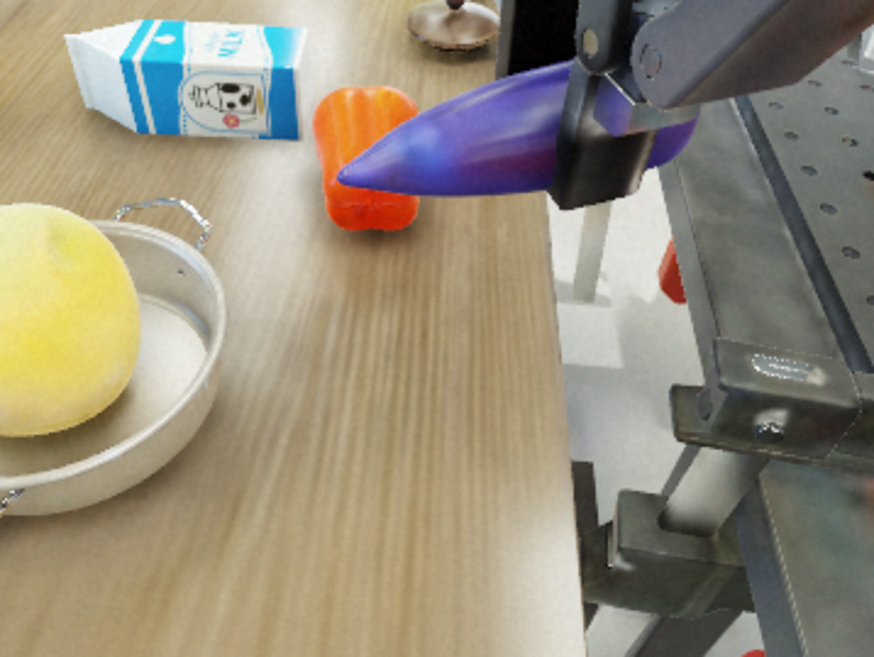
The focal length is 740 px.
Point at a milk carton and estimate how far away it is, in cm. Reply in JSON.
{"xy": [230, 79], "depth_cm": 32.9}
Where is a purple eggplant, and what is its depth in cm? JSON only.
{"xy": [484, 147], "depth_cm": 16.0}
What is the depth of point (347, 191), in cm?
28.4
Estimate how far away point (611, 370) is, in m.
1.146
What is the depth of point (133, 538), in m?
0.208
